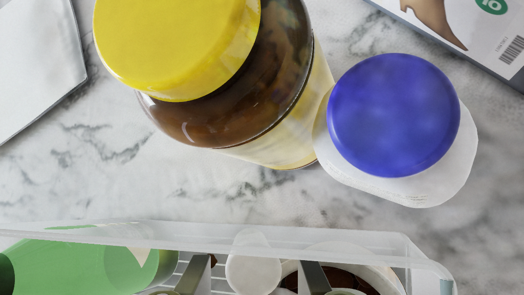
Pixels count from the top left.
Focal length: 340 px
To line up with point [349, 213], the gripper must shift right.
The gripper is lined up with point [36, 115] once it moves 21 cm to the left and 8 cm up.
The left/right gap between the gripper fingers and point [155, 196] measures 9 cm to the left.
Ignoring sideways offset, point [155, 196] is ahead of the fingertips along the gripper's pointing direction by 14 cm.
